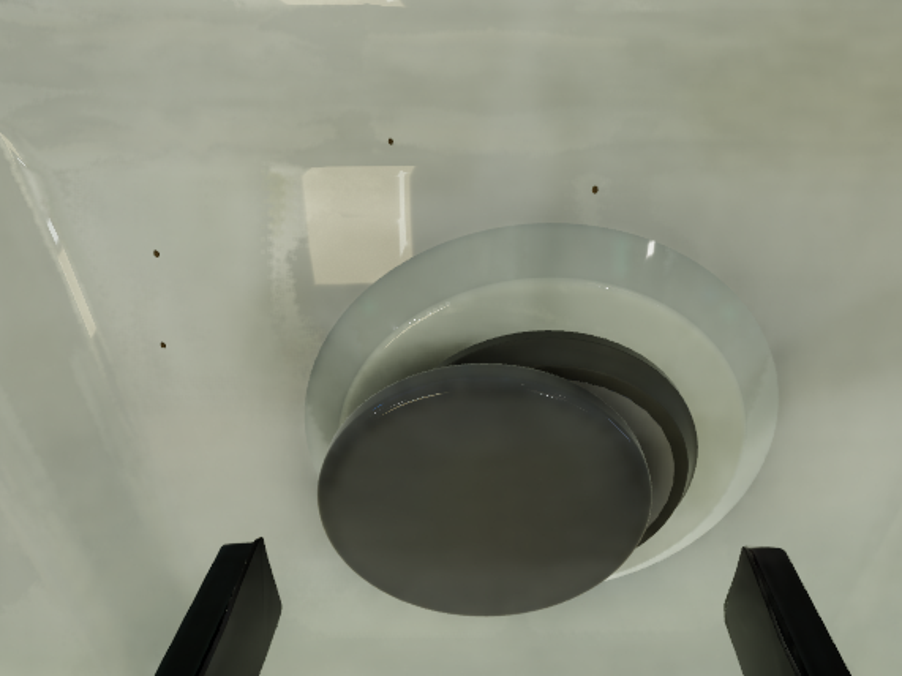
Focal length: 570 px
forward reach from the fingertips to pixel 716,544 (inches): 1
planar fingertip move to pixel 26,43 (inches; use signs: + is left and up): (3, 4)
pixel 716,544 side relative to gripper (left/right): right
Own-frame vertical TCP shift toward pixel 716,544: down
